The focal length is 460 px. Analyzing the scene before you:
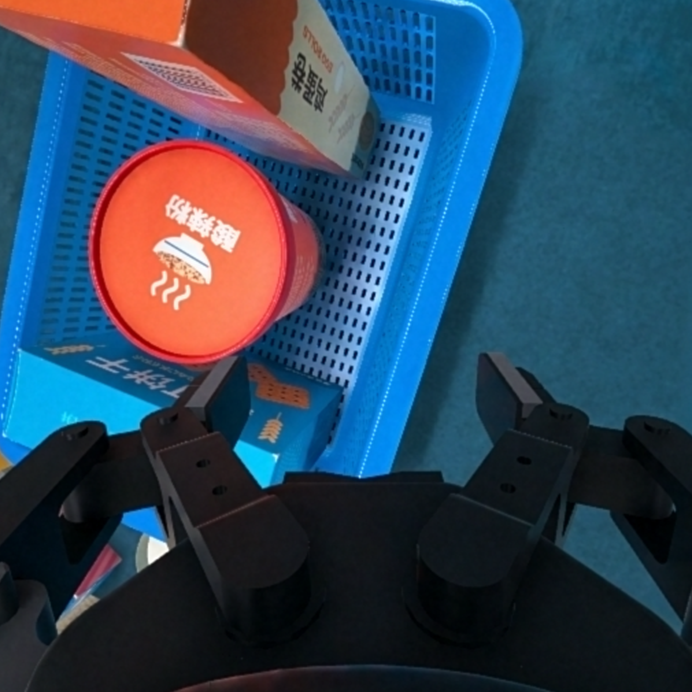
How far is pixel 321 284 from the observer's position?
35.2cm

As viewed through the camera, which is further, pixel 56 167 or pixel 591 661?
pixel 56 167

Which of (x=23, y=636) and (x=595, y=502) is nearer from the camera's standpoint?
(x=23, y=636)

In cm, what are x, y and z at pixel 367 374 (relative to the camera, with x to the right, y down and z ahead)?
(1.7, 2.1, 35.2)

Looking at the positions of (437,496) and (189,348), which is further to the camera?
(189,348)

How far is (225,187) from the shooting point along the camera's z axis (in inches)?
9.17

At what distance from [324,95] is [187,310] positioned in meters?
0.133

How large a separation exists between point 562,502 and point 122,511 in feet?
0.311

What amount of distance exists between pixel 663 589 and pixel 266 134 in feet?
0.755

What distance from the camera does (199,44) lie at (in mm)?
123

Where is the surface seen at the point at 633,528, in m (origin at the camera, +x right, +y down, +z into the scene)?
(0.062, 0.039, 0.101)

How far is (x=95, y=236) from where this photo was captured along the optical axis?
253mm

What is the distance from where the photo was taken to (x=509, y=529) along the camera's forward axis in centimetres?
6.5

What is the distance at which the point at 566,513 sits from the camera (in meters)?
0.105

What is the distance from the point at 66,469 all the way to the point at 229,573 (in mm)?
53

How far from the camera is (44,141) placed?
0.905 ft

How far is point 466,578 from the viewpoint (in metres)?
0.057
